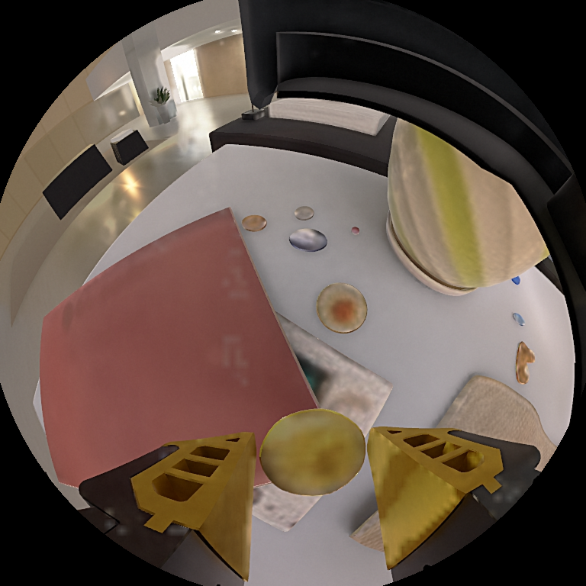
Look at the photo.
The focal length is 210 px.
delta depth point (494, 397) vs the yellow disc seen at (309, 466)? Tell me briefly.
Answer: Around 1.9 in deeper.
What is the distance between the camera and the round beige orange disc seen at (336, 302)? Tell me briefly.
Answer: 7.0 in.
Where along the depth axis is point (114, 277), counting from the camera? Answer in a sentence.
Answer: It's roughly 7.3 in from the lens.
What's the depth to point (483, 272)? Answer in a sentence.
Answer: I'd estimate 4.3 in.
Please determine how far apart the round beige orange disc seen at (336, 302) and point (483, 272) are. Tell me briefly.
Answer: Roughly 4.9 in.
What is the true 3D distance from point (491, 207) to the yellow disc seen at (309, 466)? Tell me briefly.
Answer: Approximately 6.3 in.
